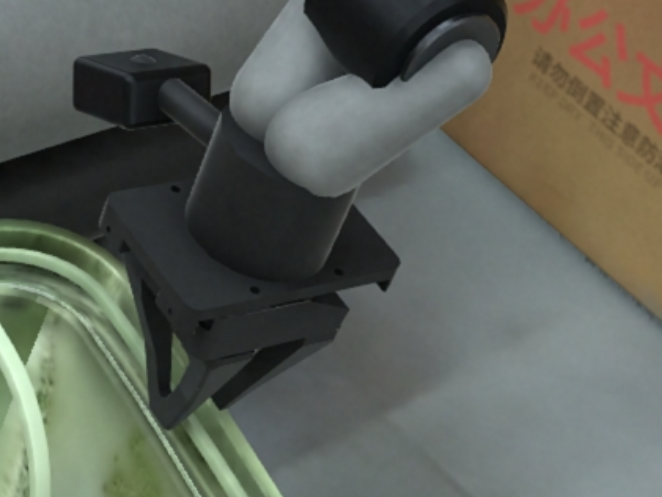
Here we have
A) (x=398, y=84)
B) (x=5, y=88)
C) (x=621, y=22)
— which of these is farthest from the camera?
(x=621, y=22)

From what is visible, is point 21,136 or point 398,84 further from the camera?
point 21,136

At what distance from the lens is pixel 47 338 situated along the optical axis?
32.95 inches

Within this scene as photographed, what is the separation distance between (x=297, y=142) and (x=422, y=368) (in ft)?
1.61

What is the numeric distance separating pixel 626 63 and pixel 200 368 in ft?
1.90

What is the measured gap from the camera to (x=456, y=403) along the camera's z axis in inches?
44.92

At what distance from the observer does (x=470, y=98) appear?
2.216 ft

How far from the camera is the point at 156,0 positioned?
0.99 meters

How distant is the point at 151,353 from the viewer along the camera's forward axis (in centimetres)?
77.4

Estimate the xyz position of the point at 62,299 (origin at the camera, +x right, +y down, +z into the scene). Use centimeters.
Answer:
(-11.5, 2.2, 83.5)

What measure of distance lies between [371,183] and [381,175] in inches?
0.53

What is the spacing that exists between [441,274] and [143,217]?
530 millimetres

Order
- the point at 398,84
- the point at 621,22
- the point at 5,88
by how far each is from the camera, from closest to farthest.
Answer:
the point at 398,84 < the point at 5,88 < the point at 621,22

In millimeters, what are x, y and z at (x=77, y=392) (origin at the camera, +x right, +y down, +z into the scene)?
(-108, 61, 828)

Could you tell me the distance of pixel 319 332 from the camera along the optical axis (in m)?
0.75

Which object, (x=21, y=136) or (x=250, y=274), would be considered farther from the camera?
(x=21, y=136)

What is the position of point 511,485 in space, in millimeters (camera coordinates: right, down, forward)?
(102, 134, 1103)

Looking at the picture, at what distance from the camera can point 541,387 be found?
117.8 centimetres

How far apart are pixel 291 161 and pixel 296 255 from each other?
0.04 metres

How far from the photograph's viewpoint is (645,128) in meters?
1.23

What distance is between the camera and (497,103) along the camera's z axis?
131.4 cm

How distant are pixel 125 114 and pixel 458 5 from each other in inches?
6.12

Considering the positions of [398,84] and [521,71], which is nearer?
[398,84]
